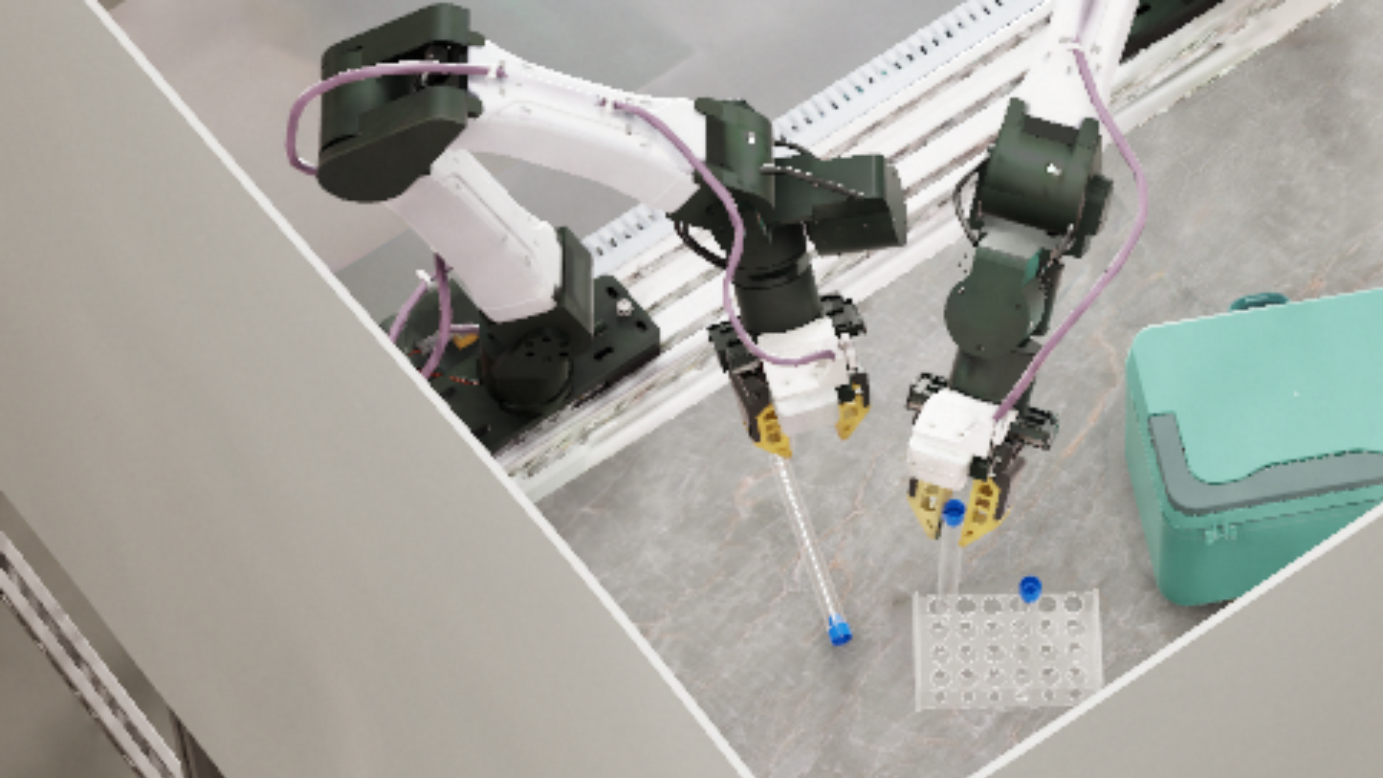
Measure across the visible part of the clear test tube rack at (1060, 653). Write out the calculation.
Physical span ≈ 13.0 cm
Edges: (915, 653), (1101, 647)
Span in the image = √((1101 - 915)² + (653 - 647)²) = 186 px
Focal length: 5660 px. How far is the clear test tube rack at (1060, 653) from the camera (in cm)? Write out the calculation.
Depth = focal length × physical span / span in the image = 5660 × 13.0 / 186 = 395.6 cm
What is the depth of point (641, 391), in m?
4.10
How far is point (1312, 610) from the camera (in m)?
3.03
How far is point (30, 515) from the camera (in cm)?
409.8
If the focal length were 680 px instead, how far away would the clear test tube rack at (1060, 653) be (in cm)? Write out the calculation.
Depth = focal length × physical span / span in the image = 680 × 13.0 / 186 = 47.5 cm
